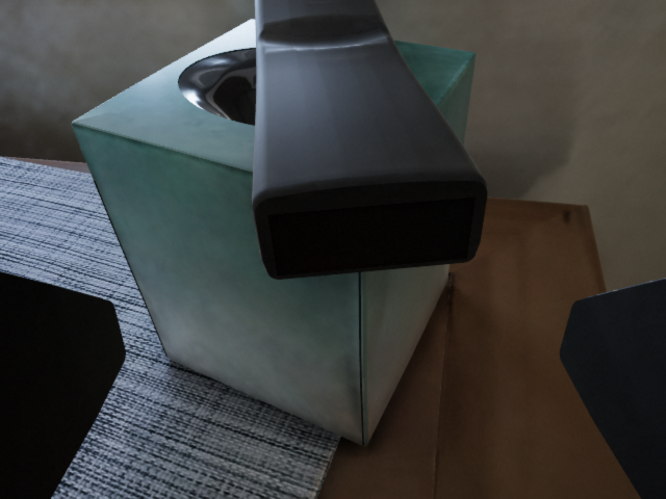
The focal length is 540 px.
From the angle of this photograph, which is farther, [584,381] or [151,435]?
[151,435]

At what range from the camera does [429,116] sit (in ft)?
0.407

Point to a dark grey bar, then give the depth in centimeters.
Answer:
(374, 128), 11.8 centimeters

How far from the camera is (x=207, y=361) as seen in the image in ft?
0.805

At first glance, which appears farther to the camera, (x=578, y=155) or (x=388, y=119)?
(x=578, y=155)

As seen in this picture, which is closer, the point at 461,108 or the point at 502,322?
the point at 461,108

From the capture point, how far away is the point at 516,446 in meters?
0.225

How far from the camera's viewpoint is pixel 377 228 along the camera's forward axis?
0.108m

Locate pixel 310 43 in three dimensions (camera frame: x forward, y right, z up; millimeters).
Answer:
(174, -7, 67)

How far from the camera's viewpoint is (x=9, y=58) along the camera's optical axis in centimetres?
46.5

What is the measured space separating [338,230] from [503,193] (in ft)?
1.208

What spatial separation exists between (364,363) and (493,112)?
0.912 feet

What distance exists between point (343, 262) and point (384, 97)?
4.6cm

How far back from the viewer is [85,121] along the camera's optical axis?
182mm

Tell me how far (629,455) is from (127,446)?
0.214m

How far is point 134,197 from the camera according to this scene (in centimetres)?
19.1

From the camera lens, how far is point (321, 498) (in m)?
0.214

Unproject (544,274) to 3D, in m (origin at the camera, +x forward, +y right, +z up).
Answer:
(0.300, 0.118, -0.014)
